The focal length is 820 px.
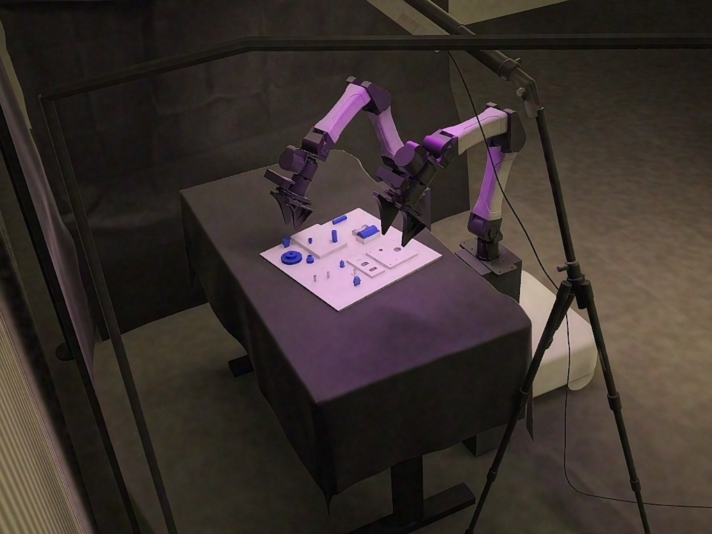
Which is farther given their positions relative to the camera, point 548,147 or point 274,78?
point 274,78

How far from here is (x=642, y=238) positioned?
12.245 feet

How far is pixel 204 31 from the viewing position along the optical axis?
314.2 cm

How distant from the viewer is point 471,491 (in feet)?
8.521

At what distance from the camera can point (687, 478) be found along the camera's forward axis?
258.8 cm

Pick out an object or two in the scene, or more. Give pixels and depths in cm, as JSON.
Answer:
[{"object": "light stand", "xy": [585, 295], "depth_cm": 198.4}]

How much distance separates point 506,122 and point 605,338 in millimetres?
1366

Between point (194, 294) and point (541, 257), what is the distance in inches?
60.52

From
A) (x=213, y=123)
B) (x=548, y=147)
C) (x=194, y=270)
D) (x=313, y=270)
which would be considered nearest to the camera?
(x=548, y=147)

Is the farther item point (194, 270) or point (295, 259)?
point (194, 270)

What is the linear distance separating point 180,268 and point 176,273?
2.8 cm

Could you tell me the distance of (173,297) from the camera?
3.441 meters

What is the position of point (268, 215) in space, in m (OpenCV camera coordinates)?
(-0.281, -0.165, 2.630)

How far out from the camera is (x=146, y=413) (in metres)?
2.982

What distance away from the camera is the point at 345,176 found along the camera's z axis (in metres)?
2.822

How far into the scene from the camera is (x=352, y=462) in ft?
6.663

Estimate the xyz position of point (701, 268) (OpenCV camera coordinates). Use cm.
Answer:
(148.5, 0.7, 350.9)

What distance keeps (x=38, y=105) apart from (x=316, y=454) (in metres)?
1.756
